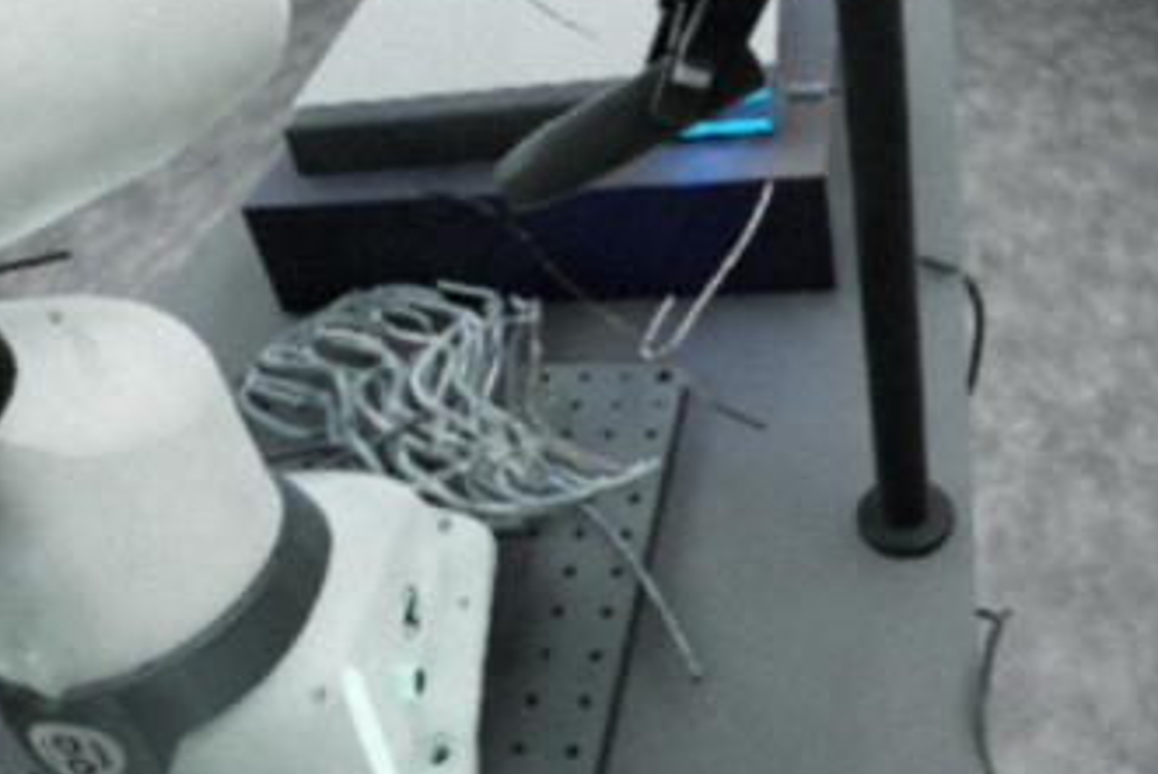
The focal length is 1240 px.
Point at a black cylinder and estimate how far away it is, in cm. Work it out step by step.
Pixel: (558, 173)
Edge pixels: (608, 87), (645, 153)
Size in the image = √((645 − 608)² + (153 − 87)²) = 76 px
Real size ≈ 3.9 cm
Distance = focal length × real size ÷ size in the image = 1240 × 3.9 ÷ 76 = 63.6 cm
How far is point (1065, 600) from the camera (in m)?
1.778
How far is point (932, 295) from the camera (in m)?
0.817
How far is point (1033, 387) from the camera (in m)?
2.166
